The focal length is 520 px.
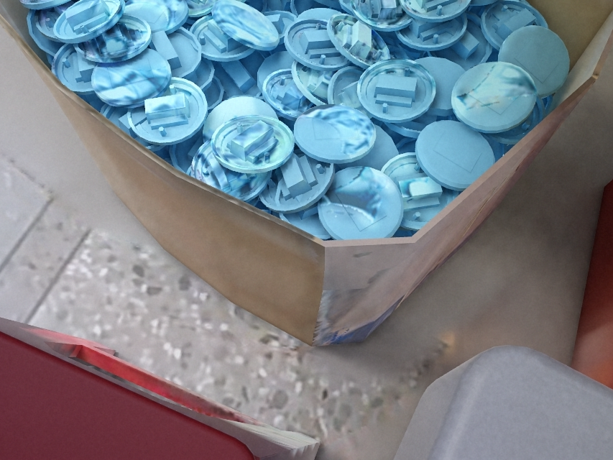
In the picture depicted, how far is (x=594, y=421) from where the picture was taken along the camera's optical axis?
18.50 inches

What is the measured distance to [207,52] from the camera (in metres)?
0.640

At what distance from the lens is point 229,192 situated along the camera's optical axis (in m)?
0.559

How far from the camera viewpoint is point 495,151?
68.2cm

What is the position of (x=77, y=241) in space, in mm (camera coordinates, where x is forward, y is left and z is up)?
(811, 361, -19)

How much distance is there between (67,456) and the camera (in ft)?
0.938

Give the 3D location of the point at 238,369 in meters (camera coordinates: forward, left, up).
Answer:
(0.736, 0.097, -0.199)

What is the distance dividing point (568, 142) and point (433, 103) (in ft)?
1.494

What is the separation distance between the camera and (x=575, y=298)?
0.795 meters

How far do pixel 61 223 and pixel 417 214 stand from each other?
1.908 feet

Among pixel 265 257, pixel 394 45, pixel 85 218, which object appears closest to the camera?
pixel 265 257

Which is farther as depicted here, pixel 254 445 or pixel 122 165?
pixel 122 165

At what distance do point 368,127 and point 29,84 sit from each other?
703 millimetres

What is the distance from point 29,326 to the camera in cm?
50.3

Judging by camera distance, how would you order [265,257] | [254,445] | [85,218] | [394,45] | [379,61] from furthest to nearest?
[85,218] > [394,45] > [379,61] > [265,257] > [254,445]

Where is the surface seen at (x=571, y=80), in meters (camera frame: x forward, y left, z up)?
(0.639, -0.329, 0.186)

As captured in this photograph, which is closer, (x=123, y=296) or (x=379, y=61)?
(x=379, y=61)

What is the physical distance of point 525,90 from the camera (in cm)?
56.2

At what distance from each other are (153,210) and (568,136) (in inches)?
28.90

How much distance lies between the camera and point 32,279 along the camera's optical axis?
78.3 centimetres

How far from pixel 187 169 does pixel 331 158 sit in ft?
0.556

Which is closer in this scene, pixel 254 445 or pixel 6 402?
pixel 6 402

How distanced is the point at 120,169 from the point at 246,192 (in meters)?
0.157
